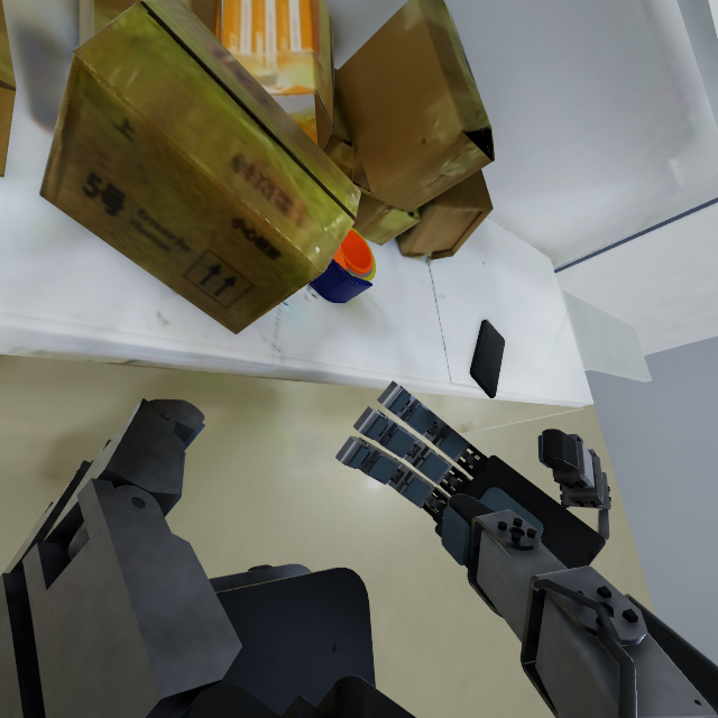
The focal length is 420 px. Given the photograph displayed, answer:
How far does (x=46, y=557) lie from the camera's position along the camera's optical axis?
0.333ft

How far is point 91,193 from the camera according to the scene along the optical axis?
0.360 metres

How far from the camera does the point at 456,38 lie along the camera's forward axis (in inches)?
20.25

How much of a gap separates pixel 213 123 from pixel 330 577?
0.809m

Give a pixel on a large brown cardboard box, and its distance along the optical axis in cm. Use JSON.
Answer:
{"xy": [171, 200], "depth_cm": 34.3}

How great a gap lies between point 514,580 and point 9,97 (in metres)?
0.436

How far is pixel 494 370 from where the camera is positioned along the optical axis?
0.851 metres

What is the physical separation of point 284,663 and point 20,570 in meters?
0.776

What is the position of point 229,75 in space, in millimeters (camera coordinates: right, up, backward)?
(-106, 231, -339)

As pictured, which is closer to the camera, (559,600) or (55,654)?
(55,654)

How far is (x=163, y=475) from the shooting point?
0.127 metres

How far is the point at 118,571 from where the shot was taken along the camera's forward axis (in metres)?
0.086

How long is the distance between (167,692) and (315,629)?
84.3 centimetres

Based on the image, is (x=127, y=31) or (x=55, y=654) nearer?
(x=55, y=654)

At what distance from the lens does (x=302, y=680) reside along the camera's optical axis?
736mm

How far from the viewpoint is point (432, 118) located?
1.632ft

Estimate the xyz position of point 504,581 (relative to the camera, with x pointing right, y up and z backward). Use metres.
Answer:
(0.058, -0.089, -0.166)

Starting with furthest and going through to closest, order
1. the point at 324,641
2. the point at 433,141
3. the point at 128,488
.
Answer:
the point at 324,641 → the point at 433,141 → the point at 128,488

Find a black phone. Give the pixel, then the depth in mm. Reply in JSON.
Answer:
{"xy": [480, 371], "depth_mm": 813}
